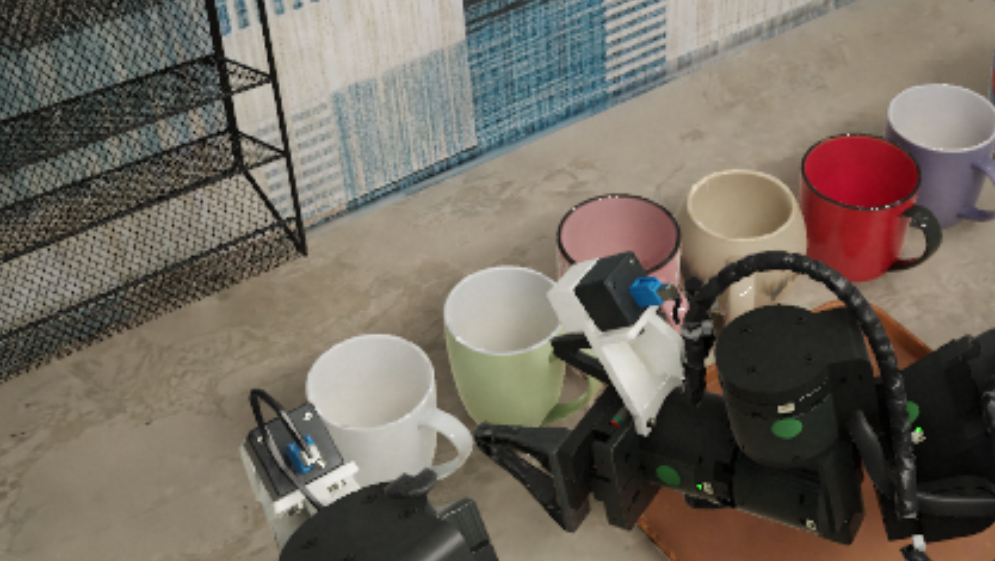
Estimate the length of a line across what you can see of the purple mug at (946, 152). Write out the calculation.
True size: about 11.5 cm
Edges: (932, 83), (961, 224)
Size in pixels = sqrt((961 - 932)^2 + (224 - 83)^2) = 144 px
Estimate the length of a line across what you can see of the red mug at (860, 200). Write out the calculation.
True size: about 11.4 cm
Edges: (840, 134), (884, 274)
Size in pixels = sqrt((884 - 840)^2 + (274 - 134)^2) = 147 px
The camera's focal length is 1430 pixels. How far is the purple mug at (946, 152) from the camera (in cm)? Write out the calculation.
Distance = focal length * true size / size in pixels = 1430 * 11.5 / 144 = 114.2 cm
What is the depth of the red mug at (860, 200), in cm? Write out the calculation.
Distance = focal length * true size / size in pixels = 1430 * 11.4 / 147 = 110.9 cm
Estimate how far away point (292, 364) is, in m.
1.086
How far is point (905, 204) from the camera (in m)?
1.059
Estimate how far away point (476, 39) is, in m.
1.213
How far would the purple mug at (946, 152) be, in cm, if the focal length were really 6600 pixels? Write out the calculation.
Distance = focal length * true size / size in pixels = 6600 * 11.5 / 144 = 527.1 cm
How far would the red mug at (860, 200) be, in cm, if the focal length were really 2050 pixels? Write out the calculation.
Distance = focal length * true size / size in pixels = 2050 * 11.4 / 147 = 159.0 cm
